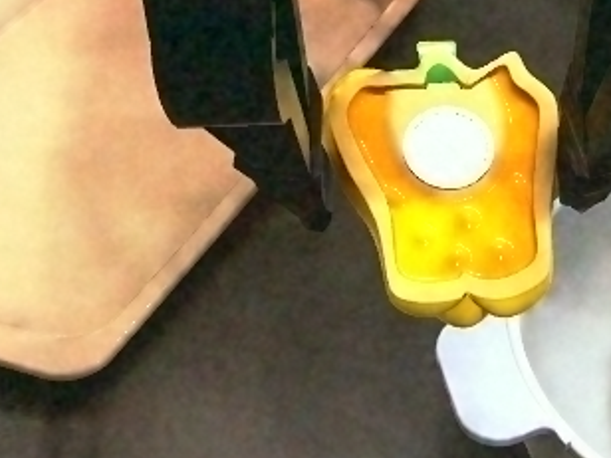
7.4 cm of clearance, enough for the yellow vegetable at (431, 203)? Return a boolean.

true

i need the depth for the yellow vegetable at (431, 203)
Answer in centimeters. Digits only.

29.2

